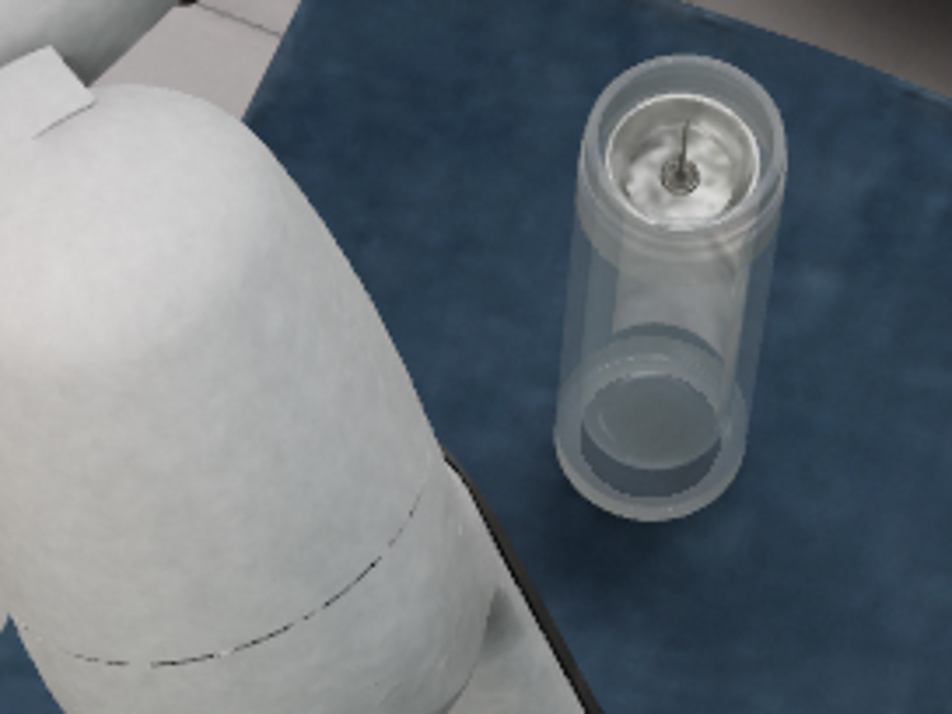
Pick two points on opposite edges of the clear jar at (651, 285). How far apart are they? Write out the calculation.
Physical size ≈ 6.2 cm
Edge pixels: (567, 276), (766, 299)
Size in pixels = √((766 − 567)² + (299 − 276)²) = 200 px
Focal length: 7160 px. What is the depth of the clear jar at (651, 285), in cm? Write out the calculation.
Distance from the camera = focal length × physical size ÷ size in pixels = 7160 × 6.2 ÷ 200 = 222.0 cm
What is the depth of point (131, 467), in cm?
163.0
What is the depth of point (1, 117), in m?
1.639
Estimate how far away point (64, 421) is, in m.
1.625
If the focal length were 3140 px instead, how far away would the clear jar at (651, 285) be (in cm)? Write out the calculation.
Distance from the camera = focal length × physical size ÷ size in pixels = 3140 × 6.2 ÷ 200 = 97.3 cm
